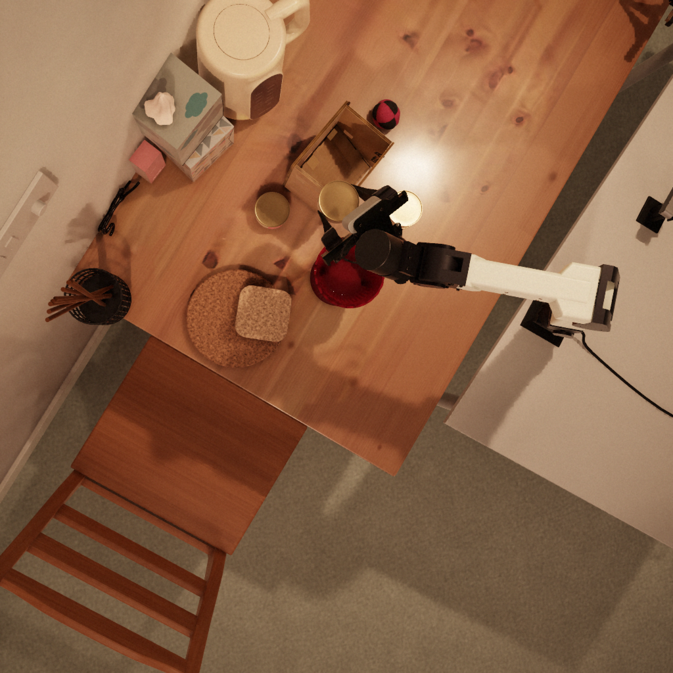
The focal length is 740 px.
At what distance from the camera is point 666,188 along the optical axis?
1555mm

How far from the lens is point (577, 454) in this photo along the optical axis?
1531 millimetres

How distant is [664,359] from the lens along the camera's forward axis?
155.8 cm

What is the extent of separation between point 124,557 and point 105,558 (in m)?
0.05

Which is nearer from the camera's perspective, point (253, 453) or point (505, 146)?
point (505, 146)

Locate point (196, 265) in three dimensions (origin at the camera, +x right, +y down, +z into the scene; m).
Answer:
(-0.272, -0.138, 1.436)

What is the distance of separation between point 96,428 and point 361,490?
0.87 metres

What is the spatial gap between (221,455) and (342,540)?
661mm

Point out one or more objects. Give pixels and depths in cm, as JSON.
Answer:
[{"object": "patterned box", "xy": [209, 151], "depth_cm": 132.4}, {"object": "cork coasters", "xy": [259, 302], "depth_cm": 140.9}, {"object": "chair", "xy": [194, 442], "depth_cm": 173.5}, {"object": "grey tissue box", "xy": [177, 95], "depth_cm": 118.8}]

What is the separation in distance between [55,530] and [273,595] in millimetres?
660

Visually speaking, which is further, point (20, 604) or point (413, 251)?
point (20, 604)

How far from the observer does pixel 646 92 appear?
2.37m

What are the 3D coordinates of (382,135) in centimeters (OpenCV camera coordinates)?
(8.2, -35.6, 131.1)

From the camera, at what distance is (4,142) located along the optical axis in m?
0.79

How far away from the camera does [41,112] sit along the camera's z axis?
2.759 feet

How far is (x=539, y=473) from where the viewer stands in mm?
1520

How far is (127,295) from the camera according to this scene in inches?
54.21

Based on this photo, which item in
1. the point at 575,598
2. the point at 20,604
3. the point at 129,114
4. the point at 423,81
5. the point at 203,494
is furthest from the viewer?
the point at 575,598
